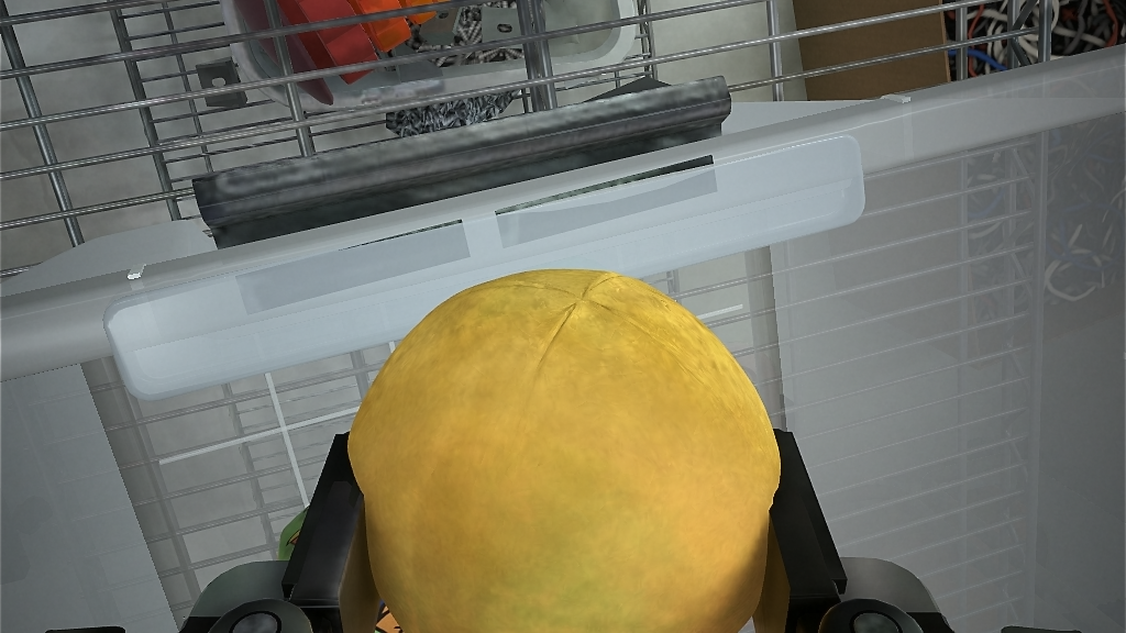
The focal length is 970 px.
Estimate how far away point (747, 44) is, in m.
0.465
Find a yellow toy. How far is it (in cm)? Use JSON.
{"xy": [587, 507], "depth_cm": 11.7}
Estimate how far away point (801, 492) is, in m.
0.134
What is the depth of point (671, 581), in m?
0.120
